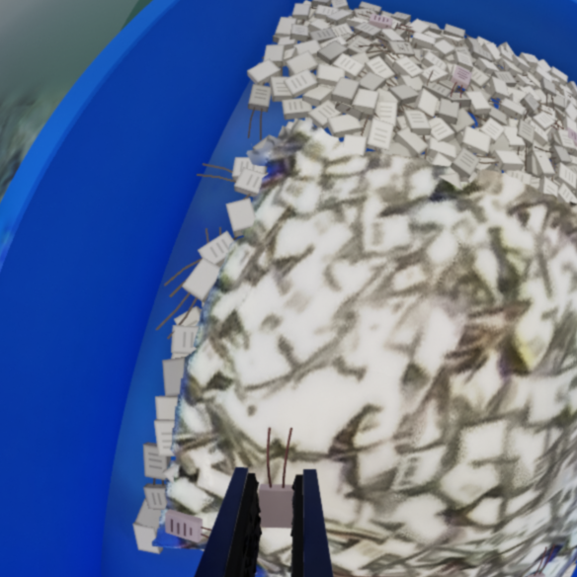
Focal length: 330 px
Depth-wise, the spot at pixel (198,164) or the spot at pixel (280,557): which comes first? The spot at pixel (280,557)
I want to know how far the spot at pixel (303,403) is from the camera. 104 mm
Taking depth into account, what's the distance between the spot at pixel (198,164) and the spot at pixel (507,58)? 217 mm
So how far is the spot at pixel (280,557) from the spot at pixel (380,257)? 121 mm
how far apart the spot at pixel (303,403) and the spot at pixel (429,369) 43 mm
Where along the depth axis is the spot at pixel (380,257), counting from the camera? 117 mm
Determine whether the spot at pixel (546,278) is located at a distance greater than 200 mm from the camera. No
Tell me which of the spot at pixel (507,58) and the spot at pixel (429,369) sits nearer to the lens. The spot at pixel (429,369)
